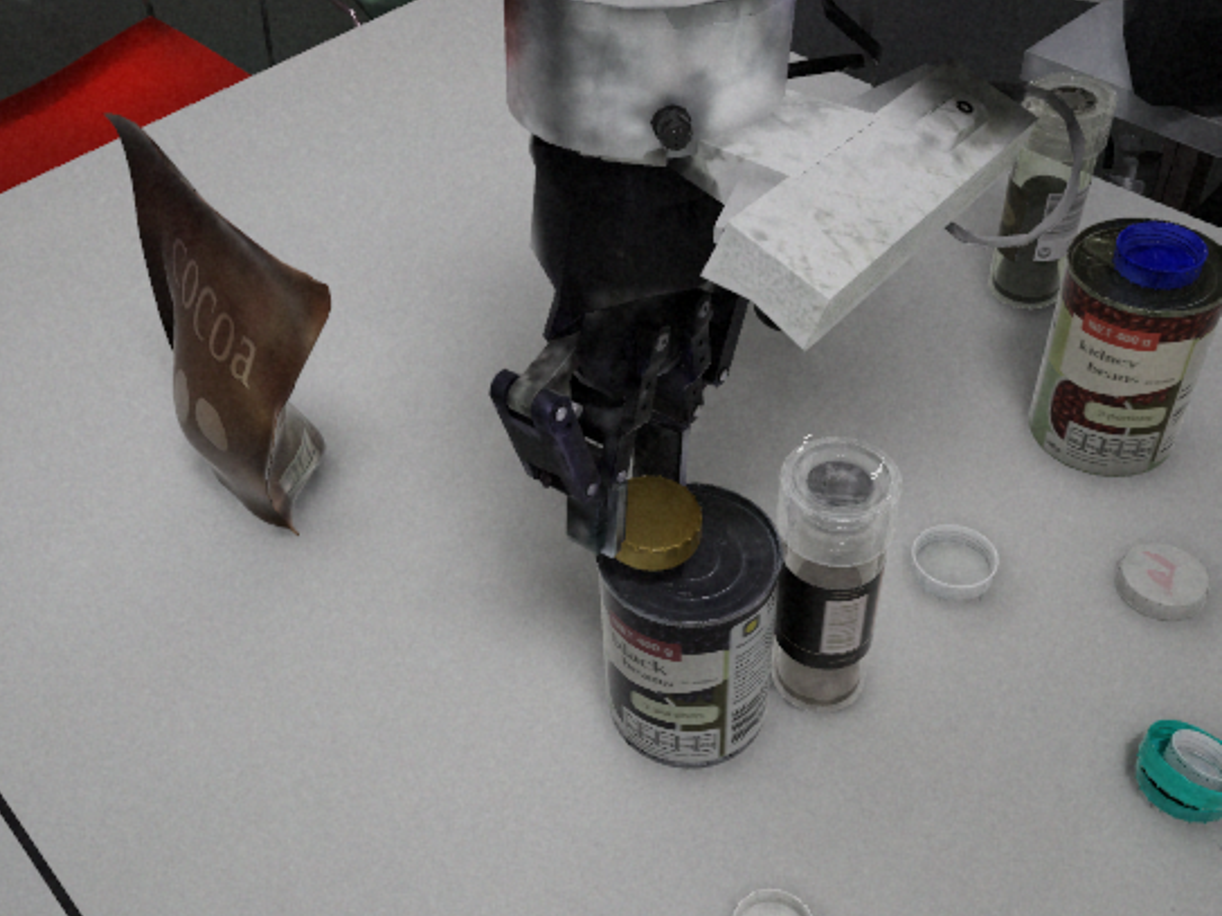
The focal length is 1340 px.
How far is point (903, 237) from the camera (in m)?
0.369
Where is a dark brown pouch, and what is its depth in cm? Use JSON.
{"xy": [237, 370], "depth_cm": 64.1}
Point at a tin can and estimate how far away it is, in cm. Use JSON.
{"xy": [1139, 365], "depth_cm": 63.8}
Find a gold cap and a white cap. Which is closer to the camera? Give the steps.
Gold cap: at (671, 512), depth: about 52.5 cm
White cap: at (944, 554), depth: about 66.3 cm
Compare the depths: 52.5 < 66.3
Answer: gold cap
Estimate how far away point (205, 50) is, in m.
1.712
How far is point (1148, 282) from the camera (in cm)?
62.9
